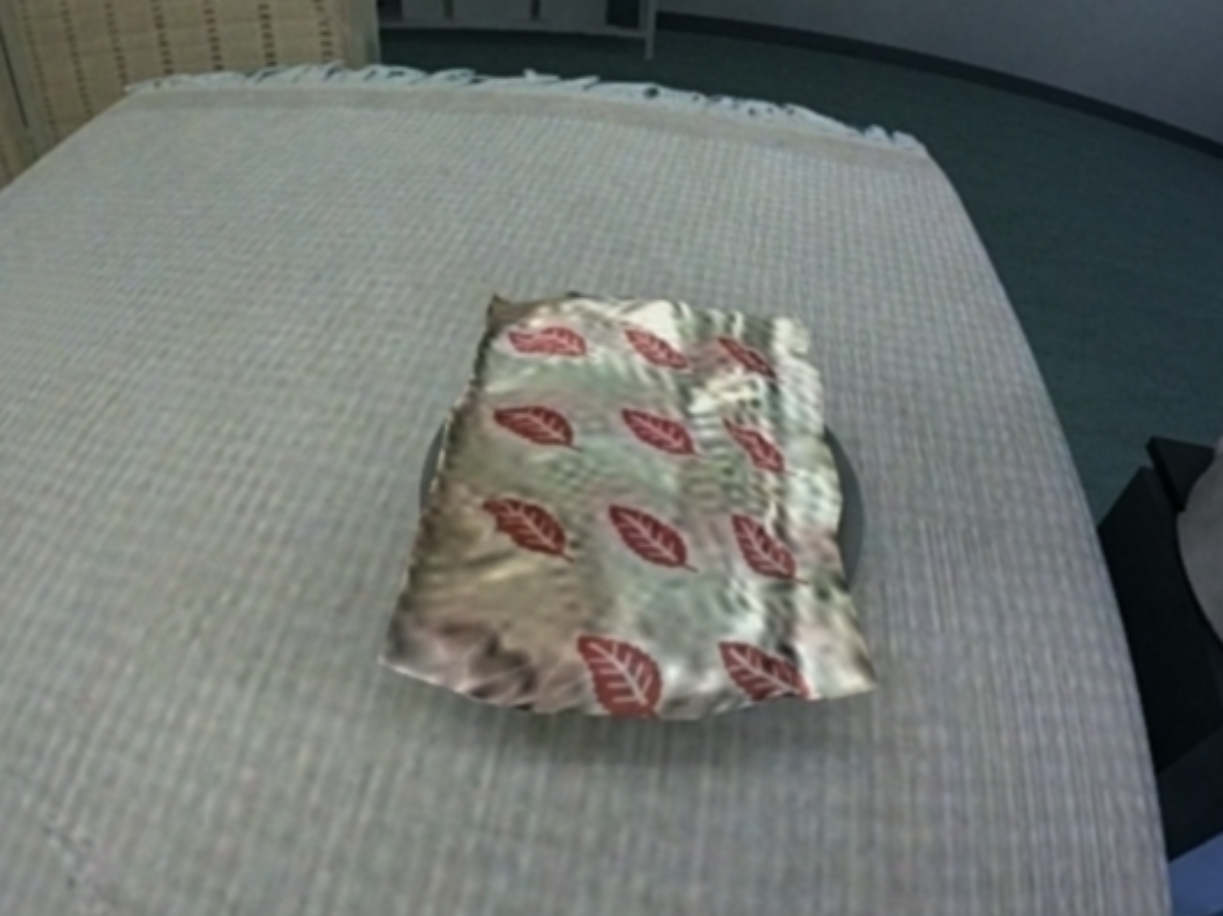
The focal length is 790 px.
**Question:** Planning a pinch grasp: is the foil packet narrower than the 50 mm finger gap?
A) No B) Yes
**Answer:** A

